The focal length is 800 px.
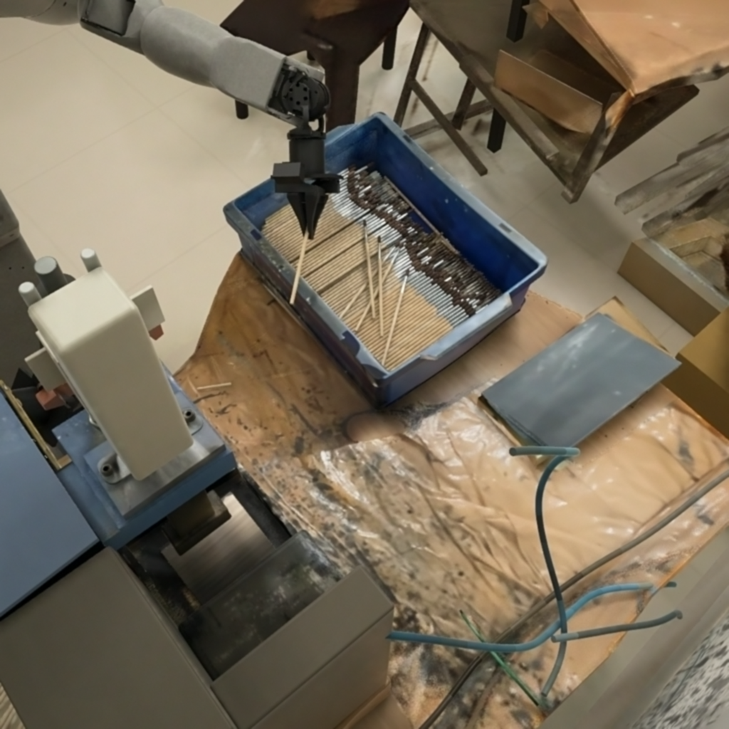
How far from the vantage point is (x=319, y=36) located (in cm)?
247.4

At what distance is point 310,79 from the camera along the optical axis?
4.007 ft

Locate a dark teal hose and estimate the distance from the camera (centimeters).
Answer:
[535,450], 75.5 centimeters

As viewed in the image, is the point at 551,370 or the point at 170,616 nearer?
the point at 170,616

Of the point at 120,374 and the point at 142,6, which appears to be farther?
the point at 142,6

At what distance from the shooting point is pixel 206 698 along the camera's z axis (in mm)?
624

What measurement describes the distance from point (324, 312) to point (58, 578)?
0.67 meters

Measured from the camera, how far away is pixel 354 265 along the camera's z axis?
54.93 inches

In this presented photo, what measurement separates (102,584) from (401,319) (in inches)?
30.49

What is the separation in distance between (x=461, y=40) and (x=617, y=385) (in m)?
1.43

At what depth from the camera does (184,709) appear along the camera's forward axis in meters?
0.62

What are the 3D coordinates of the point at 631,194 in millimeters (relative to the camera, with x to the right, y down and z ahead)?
(750, -477, 2231)

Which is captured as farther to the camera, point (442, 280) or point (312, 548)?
point (442, 280)

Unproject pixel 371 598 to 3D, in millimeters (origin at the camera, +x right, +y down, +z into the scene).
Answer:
(6, 207, 705)

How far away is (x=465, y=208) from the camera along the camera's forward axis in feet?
4.44

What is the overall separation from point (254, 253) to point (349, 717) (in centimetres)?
78.2

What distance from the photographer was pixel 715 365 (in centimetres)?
182.8

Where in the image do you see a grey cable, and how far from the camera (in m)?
(639, 540), 1.141 m

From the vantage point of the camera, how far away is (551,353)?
133.9 cm
